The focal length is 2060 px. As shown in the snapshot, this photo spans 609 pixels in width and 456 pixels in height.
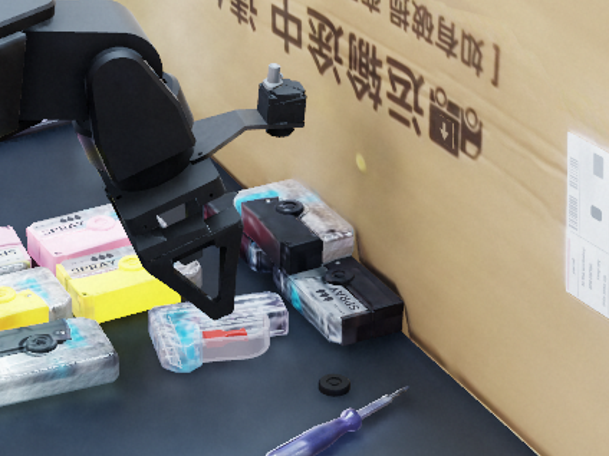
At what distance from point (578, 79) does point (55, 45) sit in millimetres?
307

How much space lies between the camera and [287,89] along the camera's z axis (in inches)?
50.97

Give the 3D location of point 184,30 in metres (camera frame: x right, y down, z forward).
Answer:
(-0.094, -0.154, 1.600)

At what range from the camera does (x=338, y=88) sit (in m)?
1.39

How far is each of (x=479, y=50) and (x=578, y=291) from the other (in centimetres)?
15.6

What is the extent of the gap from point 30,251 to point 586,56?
500mm

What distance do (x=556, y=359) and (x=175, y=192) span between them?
25.0 centimetres

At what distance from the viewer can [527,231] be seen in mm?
1215

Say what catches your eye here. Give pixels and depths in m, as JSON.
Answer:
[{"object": "screwdriver", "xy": [298, 450], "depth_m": 1.240}]

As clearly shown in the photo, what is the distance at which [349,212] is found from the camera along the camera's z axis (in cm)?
141.3

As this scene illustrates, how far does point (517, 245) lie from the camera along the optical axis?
1.23 m

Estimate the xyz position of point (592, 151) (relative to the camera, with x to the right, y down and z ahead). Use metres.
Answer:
(0.158, -0.042, 1.134)

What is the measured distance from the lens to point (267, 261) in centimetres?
143.7

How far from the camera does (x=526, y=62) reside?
1.18 m

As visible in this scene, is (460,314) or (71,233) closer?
(460,314)

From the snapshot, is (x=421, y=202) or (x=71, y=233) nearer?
(x=421, y=202)

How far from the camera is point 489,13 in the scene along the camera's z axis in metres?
1.20
